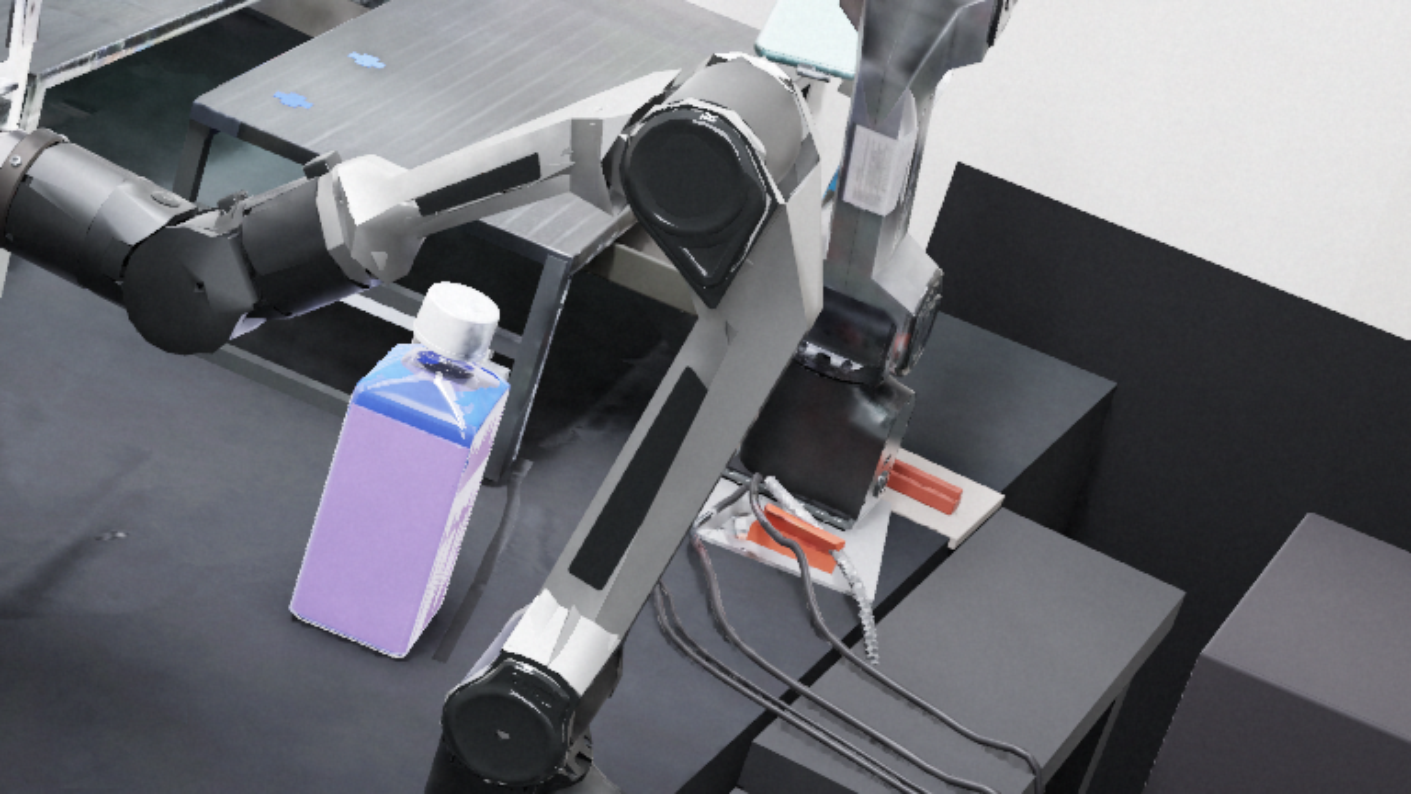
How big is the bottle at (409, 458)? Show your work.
Real size ≈ 16.3 cm
Edge pixels: (352, 639), (442, 354)
Size in pixels = √((442 − 352)² + (639 − 354)²) = 299 px
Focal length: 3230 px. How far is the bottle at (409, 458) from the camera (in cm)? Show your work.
Depth = focal length × real size / size in pixels = 3230 × 16.3 / 299 = 176.1 cm
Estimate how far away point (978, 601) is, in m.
2.001
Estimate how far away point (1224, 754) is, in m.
2.126
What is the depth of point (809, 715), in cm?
179.5
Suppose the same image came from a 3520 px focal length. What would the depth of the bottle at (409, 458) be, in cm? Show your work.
Depth = focal length × real size / size in pixels = 3520 × 16.3 / 299 = 191.9 cm
